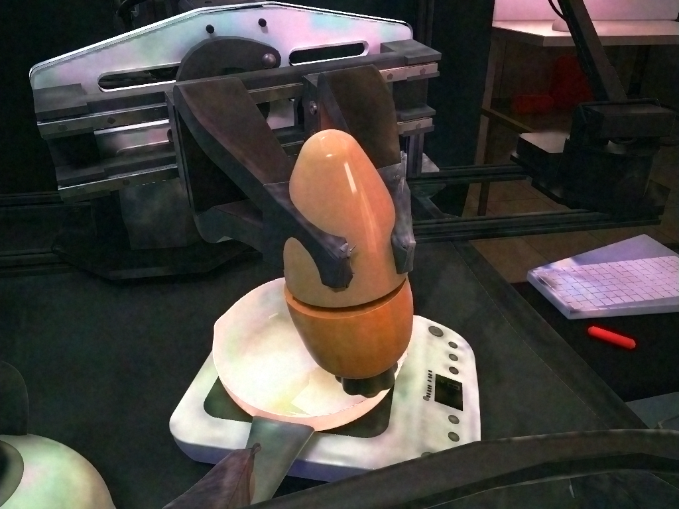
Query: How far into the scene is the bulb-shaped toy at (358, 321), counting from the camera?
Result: 0.155 meters
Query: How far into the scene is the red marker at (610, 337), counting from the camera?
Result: 0.892 meters
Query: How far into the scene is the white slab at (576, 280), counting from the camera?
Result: 1.033 meters
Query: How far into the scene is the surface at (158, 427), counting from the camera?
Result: 0.375 meters
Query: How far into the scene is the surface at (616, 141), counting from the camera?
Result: 0.651 meters
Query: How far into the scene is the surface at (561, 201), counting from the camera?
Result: 0.679 meters
